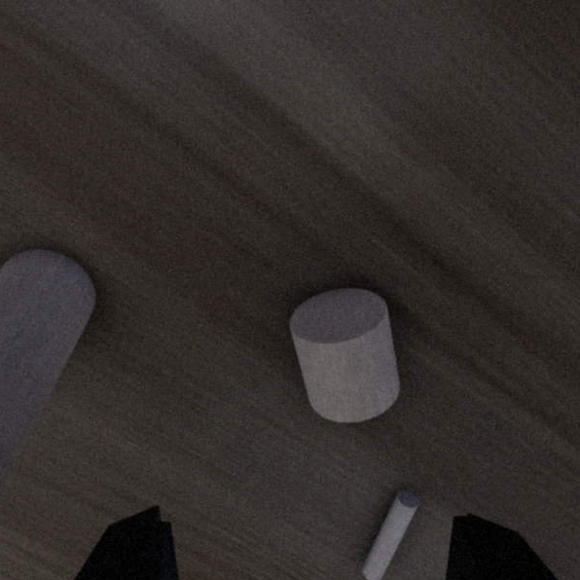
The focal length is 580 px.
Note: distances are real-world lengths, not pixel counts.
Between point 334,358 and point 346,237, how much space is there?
0.124ft

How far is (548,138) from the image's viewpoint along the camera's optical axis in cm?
16.1

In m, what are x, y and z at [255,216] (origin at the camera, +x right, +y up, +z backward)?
(-0.010, 0.022, -0.170)

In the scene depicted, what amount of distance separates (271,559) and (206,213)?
16.2 cm

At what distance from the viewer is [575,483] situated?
0.752ft

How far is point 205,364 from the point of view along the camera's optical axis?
0.645 ft

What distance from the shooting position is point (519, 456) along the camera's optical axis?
8.72 inches

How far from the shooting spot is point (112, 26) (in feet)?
0.473

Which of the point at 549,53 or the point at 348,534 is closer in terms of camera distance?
the point at 549,53

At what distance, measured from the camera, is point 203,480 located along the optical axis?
0.224m

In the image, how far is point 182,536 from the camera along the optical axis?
241 mm

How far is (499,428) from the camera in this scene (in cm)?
21.4

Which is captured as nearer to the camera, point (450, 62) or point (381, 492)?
point (450, 62)

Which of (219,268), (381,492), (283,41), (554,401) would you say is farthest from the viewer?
(381,492)

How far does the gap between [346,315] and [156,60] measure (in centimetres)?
8.6

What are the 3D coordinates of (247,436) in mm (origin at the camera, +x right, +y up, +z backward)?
(-16, -54, -213)

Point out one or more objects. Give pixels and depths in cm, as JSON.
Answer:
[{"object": "wooden cylinder", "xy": [354, 379], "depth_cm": 16.4}, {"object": "small thin white stick", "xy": [399, 517], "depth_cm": 22.4}, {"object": "long cylinder", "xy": [8, 366], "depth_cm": 13.1}]

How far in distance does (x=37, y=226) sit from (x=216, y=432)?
0.096 metres
